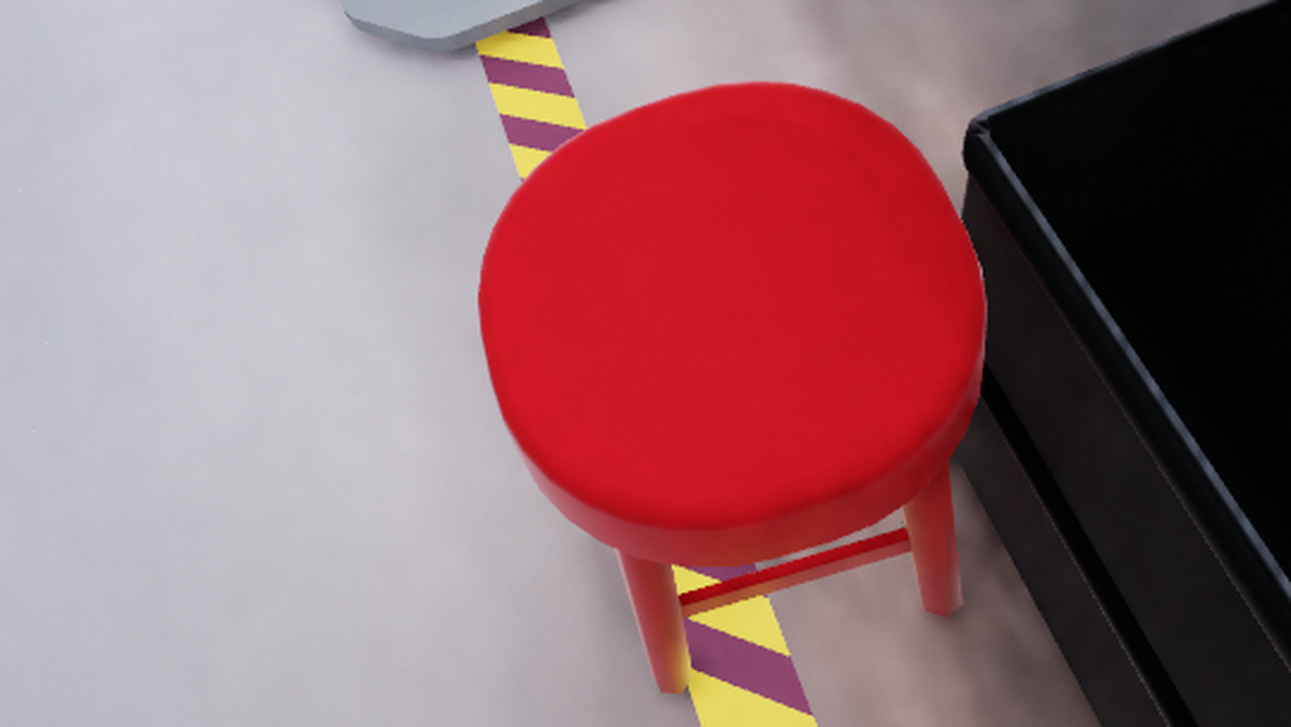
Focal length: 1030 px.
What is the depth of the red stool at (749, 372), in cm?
57.0
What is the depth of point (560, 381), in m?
0.596
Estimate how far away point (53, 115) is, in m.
1.481
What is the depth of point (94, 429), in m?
1.219
